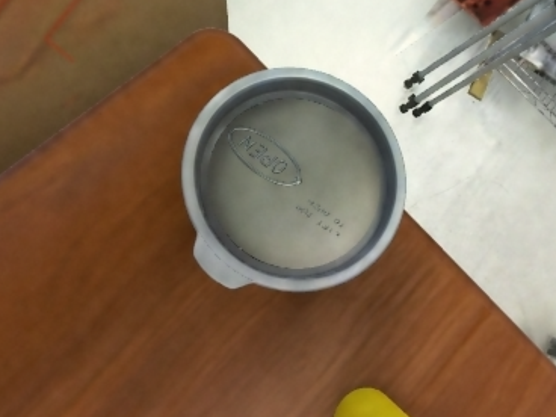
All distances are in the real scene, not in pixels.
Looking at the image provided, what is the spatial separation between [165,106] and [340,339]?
132 mm

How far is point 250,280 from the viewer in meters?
0.087

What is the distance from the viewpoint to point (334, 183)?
0.330 feet

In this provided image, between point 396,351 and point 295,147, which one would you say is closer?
point 295,147

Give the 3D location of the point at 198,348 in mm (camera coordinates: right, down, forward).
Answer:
(-32, 59, 136)

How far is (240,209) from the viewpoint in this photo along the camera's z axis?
9.7 centimetres

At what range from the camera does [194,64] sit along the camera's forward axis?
0.157 m

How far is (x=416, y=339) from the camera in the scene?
0.476ft

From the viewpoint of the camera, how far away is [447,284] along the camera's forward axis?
151 mm

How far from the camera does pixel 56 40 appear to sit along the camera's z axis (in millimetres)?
152

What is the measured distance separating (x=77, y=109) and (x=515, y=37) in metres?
0.846

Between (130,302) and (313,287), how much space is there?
87 mm

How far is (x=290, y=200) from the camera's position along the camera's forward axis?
9.9 centimetres

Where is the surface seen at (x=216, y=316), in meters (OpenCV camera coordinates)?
(-0.024, 0.047, 0.139)

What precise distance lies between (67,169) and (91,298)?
0.054 meters

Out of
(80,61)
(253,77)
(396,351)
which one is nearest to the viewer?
(253,77)

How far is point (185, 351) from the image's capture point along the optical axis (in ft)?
0.445

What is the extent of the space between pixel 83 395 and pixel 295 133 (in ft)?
0.421

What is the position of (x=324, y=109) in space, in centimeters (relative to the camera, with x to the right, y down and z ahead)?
(1.6, -3.2, 10.5)

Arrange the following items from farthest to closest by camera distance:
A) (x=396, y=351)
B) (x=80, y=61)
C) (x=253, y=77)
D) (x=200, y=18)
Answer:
(x=200, y=18) → (x=80, y=61) → (x=396, y=351) → (x=253, y=77)

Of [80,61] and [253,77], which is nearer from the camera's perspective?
[253,77]

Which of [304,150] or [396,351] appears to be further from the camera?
[396,351]

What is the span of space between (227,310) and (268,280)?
2.42 inches
